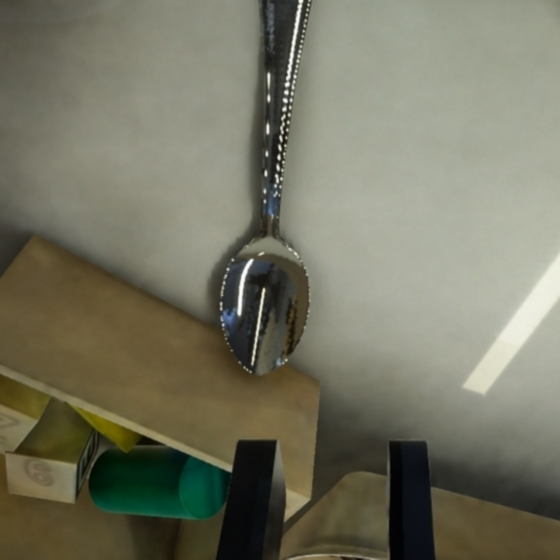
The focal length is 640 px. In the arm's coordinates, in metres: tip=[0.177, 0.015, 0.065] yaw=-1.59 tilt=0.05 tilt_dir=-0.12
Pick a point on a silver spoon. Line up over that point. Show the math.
Silver spoon: at (258, 332)
Spot straight below the gripper: (347, 171)
Gap right in the image ≈ -0.037 m
Gap up in the image ≈ -0.066 m
Image right, in the arm's axes = (cos(yaw), sin(yaw)) = (cos(-1.59), sin(-1.59)) = (-0.019, -1.000)
Image up, in the arm's axes = (-sin(yaw), cos(yaw)) = (1.000, -0.019)
Move = gap right * image right + gap up * image up = -0.037 * (-0.019, -1.000) + (-0.066) * (1.000, -0.019) = (-0.065, 0.038) m
New position = tip + move = (0.177, 0.015) + (-0.065, 0.038) = (0.112, 0.053) m
Distance to move = sqrt((-0.065)^2 + 0.038^2) = 0.075 m
Already lined up (within 0.02 m)? 0.075 >= 0.02, so no
